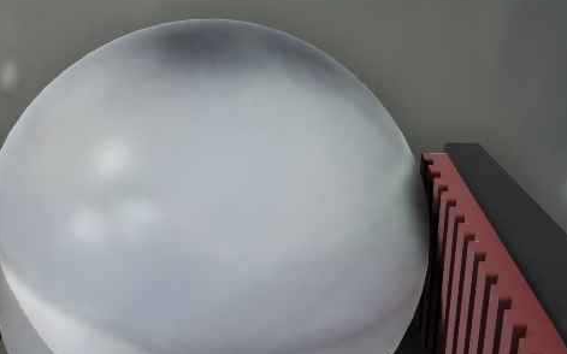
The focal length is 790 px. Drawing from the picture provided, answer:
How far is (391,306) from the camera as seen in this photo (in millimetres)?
83

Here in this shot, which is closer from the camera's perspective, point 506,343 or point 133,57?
point 506,343

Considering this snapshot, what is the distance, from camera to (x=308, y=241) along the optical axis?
0.245ft

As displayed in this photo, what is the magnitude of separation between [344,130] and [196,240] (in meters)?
0.020

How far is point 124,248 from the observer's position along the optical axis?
0.073m

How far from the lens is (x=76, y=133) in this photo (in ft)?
0.255

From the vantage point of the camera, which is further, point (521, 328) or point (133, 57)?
point (133, 57)

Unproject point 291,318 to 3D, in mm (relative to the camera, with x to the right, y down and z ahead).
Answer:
(1, 13, 75)

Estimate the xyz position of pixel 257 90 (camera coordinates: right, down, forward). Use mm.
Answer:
(-3, -9, 79)

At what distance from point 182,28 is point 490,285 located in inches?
1.69

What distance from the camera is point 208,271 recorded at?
7.2 centimetres

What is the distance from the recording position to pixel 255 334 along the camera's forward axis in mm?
74

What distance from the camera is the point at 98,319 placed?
7.4 centimetres

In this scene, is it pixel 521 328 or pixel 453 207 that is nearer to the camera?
pixel 521 328

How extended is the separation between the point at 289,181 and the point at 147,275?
0.016 meters

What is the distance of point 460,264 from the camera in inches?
3.04

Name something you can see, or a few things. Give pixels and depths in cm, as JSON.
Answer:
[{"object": "light bulb", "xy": [213, 231], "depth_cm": 7.2}]

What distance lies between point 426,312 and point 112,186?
0.041 m
